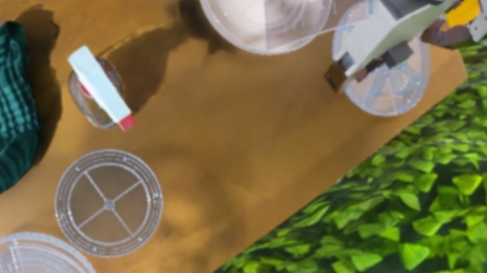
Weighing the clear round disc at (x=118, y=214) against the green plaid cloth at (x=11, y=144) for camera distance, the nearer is the green plaid cloth.
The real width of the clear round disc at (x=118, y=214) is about 16.6 centimeters.
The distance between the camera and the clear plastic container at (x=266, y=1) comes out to 64.4 centimeters.
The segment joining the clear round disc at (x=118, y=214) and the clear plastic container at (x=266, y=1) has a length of 41.4 centimeters.
